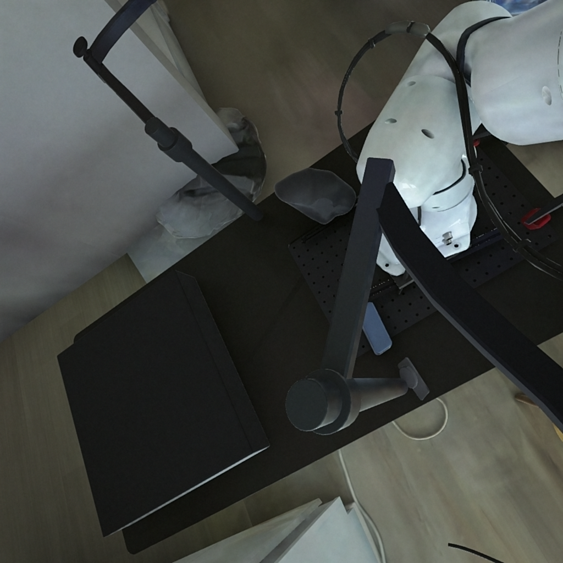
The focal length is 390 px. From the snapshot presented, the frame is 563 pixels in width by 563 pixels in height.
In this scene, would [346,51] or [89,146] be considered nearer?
[89,146]

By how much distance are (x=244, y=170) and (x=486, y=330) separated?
1.661 m

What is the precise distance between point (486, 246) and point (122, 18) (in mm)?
855

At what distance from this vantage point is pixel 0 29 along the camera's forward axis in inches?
42.25

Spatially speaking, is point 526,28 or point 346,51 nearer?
point 526,28

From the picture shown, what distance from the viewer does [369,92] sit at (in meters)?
1.797

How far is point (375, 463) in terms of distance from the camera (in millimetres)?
1423

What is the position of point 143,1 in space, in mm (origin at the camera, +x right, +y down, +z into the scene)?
(-277, -561, 771)

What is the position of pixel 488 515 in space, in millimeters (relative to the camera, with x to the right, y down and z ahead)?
(677, 767, 1259)

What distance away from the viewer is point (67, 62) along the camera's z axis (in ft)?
3.981

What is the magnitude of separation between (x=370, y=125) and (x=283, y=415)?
703 millimetres

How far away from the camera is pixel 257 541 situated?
1.090 m

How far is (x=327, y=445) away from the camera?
801 mm

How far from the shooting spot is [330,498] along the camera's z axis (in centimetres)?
145.4

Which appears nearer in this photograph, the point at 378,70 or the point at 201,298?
the point at 201,298

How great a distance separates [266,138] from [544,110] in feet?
5.863

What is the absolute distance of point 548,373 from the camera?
244 mm
